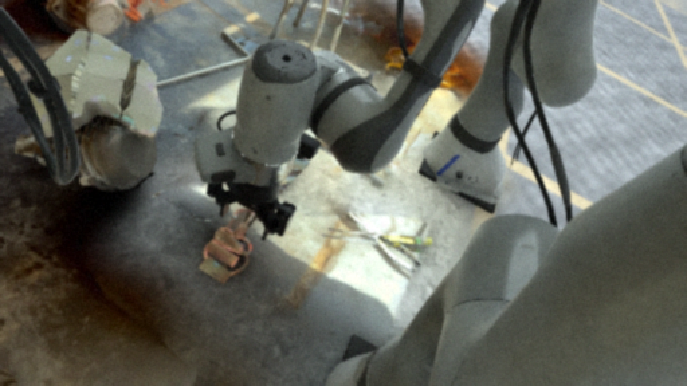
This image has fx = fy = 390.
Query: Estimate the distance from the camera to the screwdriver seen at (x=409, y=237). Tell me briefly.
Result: 781 mm, roughly.
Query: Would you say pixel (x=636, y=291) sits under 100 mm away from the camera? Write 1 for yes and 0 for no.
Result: 0
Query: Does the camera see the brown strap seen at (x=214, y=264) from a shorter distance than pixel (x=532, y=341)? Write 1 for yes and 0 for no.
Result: 0
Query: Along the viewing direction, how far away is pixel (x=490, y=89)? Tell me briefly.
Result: Estimated at 791 mm.
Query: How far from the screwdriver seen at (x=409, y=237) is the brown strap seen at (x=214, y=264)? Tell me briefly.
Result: Straight line: 374 mm.
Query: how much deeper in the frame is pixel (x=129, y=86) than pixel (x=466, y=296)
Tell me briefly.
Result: It's 261 mm farther away.
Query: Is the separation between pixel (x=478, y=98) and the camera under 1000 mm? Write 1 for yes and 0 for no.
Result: 1
